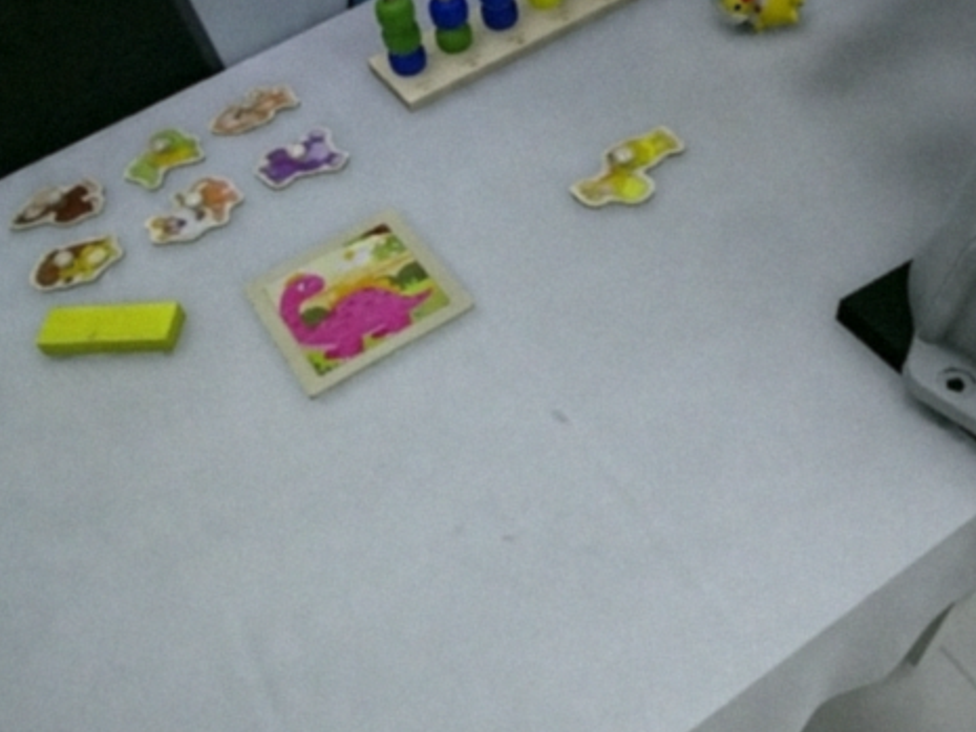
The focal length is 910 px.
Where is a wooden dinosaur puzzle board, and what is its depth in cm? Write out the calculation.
Pixel: (276, 326)
Opposite edges: (277, 344), (434, 254)
Span in pixels = √((434 − 277)² + (344 − 254)²) = 181 px
True span ≈ 11.1 cm
Distance from the camera = focal length × true span ÷ span in pixels = 910 × 11.1 ÷ 181 = 55.8 cm
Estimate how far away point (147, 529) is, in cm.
47.8
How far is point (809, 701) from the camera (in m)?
0.45
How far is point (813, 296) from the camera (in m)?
0.50
